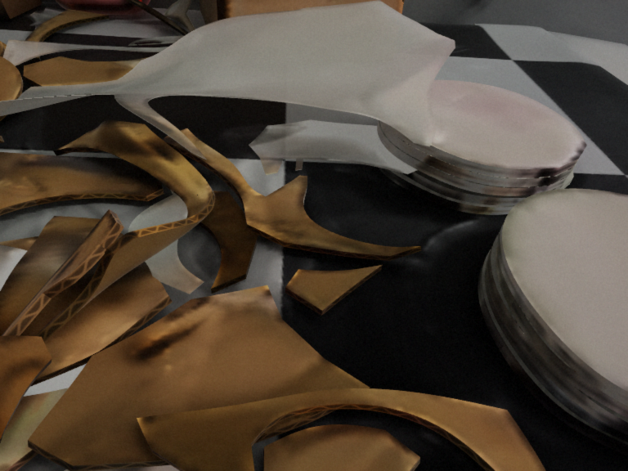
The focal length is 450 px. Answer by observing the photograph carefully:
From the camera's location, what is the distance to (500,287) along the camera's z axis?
0.383ft

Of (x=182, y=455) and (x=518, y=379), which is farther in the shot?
(x=518, y=379)

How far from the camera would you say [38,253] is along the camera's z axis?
0.12 m

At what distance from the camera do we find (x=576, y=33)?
37.0 cm

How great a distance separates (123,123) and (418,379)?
12.2cm

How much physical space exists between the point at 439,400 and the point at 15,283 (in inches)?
4.09

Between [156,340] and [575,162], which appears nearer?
[156,340]

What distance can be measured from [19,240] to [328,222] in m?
0.09

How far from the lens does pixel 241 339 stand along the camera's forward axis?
11.0cm

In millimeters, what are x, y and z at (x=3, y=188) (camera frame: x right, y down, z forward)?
(-100, -15, 143)

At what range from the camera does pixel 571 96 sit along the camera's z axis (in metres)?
0.24

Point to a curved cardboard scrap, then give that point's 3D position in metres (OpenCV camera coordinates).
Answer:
(220, 430), at (-0.018, 0.038, 0.088)

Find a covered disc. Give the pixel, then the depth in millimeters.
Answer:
(528, 182), 151 millimeters

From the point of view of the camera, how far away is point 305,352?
10.8 cm

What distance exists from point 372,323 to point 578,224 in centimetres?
6.5

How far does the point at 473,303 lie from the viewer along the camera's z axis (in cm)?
12.8

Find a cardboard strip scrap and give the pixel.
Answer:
[61,282]

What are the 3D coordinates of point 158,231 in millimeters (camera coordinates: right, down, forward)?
(-39, -1, 112)

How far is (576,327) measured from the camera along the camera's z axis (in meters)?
0.10

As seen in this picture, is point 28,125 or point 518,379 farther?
point 28,125
